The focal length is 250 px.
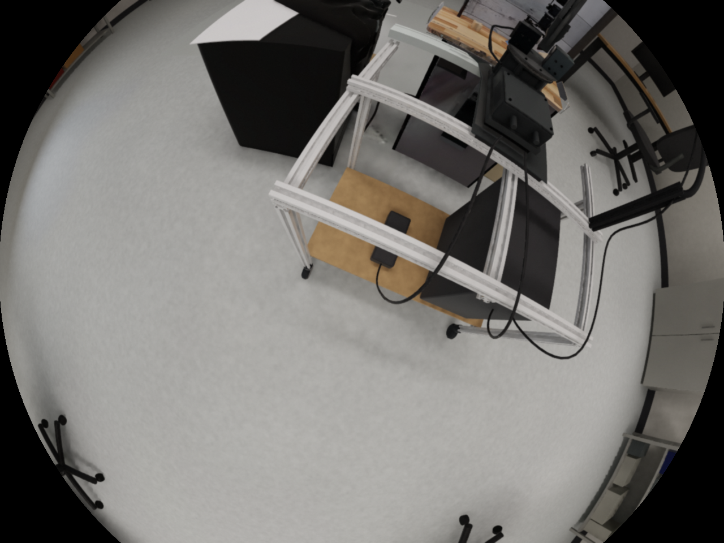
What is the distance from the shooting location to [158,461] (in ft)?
1.87

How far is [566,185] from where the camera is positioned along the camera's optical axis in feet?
3.49

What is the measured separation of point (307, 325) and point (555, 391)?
1.19 m

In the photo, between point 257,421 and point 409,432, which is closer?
point 257,421

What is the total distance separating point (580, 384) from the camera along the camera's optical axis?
89.8 cm

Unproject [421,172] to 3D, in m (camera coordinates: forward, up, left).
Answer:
(0.900, 0.382, -0.231)

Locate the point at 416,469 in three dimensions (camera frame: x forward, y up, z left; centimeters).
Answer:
(73.1, -75.4, -20.6)

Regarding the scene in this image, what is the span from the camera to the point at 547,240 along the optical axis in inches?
15.30

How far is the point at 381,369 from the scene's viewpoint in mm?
773

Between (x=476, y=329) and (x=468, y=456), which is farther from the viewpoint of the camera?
(x=468, y=456)

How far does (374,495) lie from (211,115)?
1.71 meters

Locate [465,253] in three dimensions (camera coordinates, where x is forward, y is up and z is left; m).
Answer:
(0.477, 0.037, -0.210)

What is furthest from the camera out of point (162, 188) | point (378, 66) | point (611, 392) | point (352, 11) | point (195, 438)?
point (611, 392)

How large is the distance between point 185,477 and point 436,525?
111.8cm

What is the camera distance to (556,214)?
15.93 inches

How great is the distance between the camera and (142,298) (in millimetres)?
673

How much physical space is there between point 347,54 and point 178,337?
967 mm

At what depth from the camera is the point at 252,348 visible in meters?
0.72

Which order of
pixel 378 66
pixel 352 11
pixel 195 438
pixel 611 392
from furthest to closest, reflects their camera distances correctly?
pixel 611 392
pixel 195 438
pixel 352 11
pixel 378 66

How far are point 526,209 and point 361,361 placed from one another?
2.168ft

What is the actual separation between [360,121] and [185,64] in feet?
4.55

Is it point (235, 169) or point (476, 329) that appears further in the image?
point (235, 169)

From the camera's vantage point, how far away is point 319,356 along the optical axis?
2.463 ft
